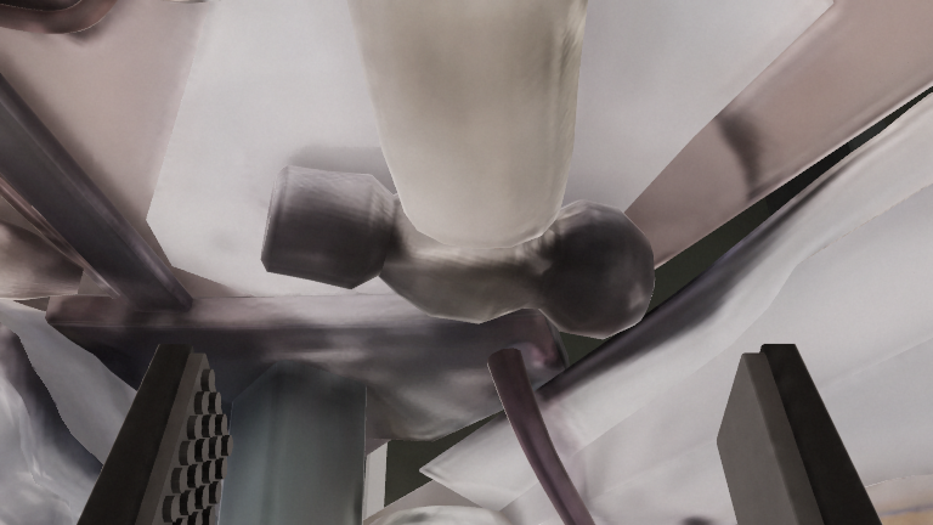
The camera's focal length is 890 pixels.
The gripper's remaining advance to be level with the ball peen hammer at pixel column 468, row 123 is 2.9 cm.
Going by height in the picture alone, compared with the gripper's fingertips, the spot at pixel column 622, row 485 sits lower.
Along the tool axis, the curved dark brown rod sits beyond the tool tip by 5.8 cm.
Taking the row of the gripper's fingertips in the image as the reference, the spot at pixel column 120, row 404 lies below it.
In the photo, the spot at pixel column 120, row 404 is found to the left of the gripper.
